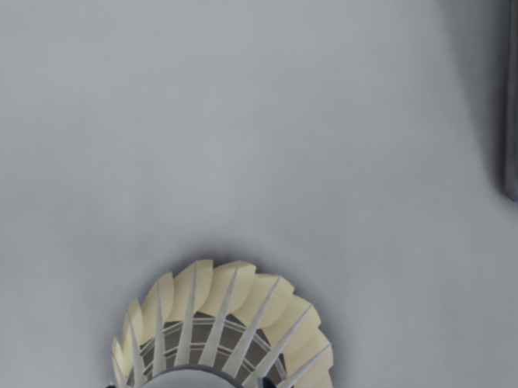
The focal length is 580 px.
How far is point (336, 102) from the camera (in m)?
0.191
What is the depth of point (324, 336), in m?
0.171
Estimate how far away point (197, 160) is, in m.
0.190
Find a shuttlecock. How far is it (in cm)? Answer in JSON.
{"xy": [307, 364], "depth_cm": 14.7}
